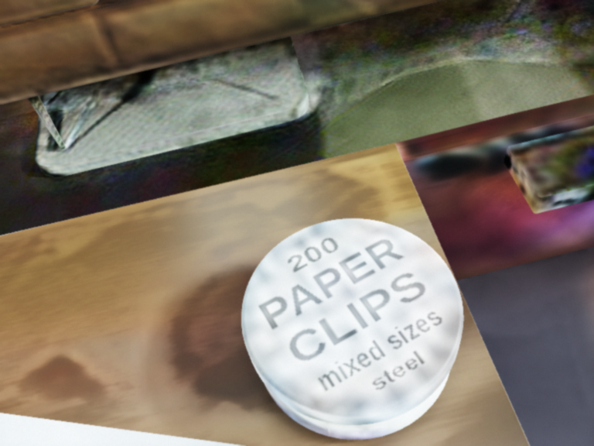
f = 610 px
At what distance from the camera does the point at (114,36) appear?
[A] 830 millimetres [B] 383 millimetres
[A] 830 millimetres
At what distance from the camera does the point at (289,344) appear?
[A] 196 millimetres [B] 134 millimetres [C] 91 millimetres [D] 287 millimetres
[D] 287 millimetres
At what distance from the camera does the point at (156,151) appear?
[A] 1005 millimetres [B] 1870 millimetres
[A] 1005 millimetres
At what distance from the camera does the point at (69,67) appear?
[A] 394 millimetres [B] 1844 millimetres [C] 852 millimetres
[C] 852 millimetres
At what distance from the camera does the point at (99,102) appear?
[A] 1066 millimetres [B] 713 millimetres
[A] 1066 millimetres
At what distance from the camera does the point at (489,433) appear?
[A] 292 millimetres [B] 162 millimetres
[A] 292 millimetres
